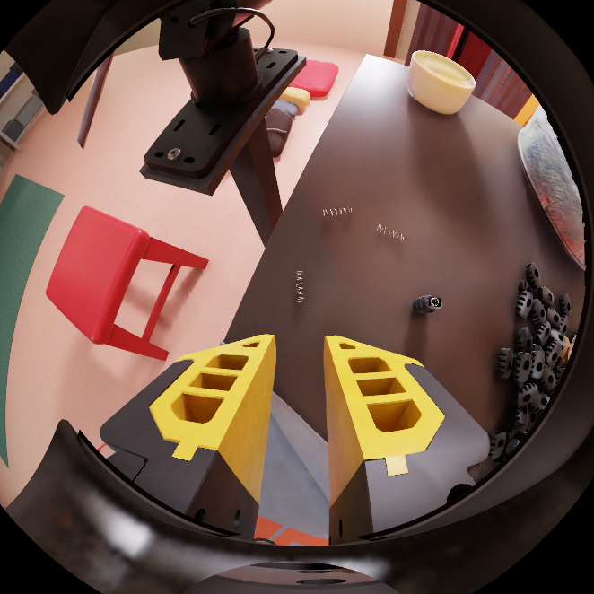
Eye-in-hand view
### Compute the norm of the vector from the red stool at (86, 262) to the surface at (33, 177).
The distance from the red stool at (86, 262) to the surface at (33, 177) is 139.4 centimetres.

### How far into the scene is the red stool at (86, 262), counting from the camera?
From the lens, the red stool at (86, 262) is about 38.0 centimetres away.

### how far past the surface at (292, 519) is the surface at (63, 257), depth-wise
The surface at (63, 257) is more remote from the camera than the surface at (292, 519) by 26.1 centimetres.

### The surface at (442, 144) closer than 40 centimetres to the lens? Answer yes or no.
Yes.

